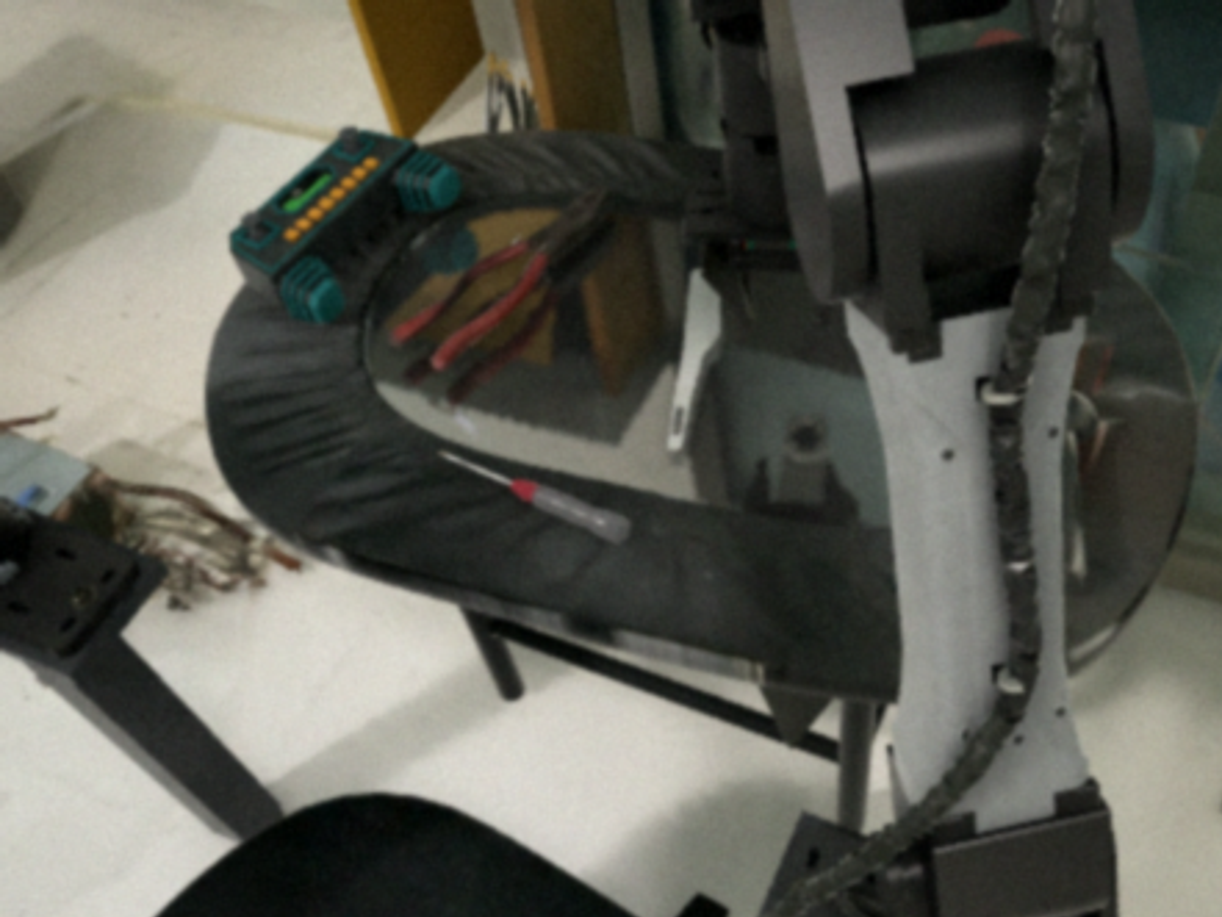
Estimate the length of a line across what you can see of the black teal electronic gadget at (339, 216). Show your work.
Real size ~ 16.2 cm
Edges: (261, 293), (417, 141)
Size in the image = sqrt((417 - 261)**2 + (293 - 141)**2) = 218 px
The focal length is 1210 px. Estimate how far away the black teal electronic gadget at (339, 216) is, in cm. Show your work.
Depth = focal length * real size / size in the image = 1210 * 16.2 / 218 = 89.9 cm
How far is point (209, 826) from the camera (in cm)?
106.0
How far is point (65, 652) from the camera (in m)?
0.686
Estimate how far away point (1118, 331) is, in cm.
78.9
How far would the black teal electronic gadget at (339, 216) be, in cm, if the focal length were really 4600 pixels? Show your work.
Depth = focal length * real size / size in the image = 4600 * 16.2 / 218 = 341.8 cm
